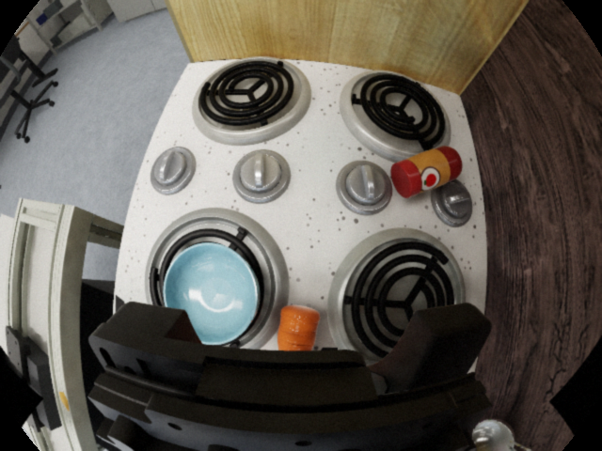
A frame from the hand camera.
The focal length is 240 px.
1. Distance of the dial at pixel [173, 167] from the lens? Roughly is fine. Reply in plain English.
In this image, the depth of the dial at pixel [173, 167] is roughly 0.21 metres.
2. please estimate depth for point [249, 195]
Roughly is fine. Reply in plain English.
The estimated depth of point [249, 195] from the camera is 0.21 metres.
3. Quick one: depth of the sauce bottle at pixel [432, 164]? Roughly is fine. Reply in plain English.
From where the picture was taken, the sauce bottle at pixel [432, 164] is about 0.18 metres away.
4. depth check: point [324, 256] beyond the light blue bowl at pixel [213, 287]? Write 1 for yes and 0 for no.
1
5. Report the depth value at point [214, 318]. Roughly is fine. Reply in plain English.
The camera sees point [214, 318] at a depth of 0.17 metres.
6. How far is point [294, 299] from me, looking through this camera? Roughly is fine. Reply in plain English.
The camera sees point [294, 299] at a depth of 0.19 metres.
7. depth from camera for point [344, 241]
Roughly is fine. Reply in plain English.
Looking through the camera, point [344, 241] is about 0.21 metres away.
8. Report the point-to-point distance between the sauce bottle at pixel [432, 164] and the light blue bowl at pixel [213, 287]. Roughly is fine. Reply in plain English.
Measured in 3D, the distance from the sauce bottle at pixel [432, 164] to the light blue bowl at pixel [213, 287] is 0.21 metres.
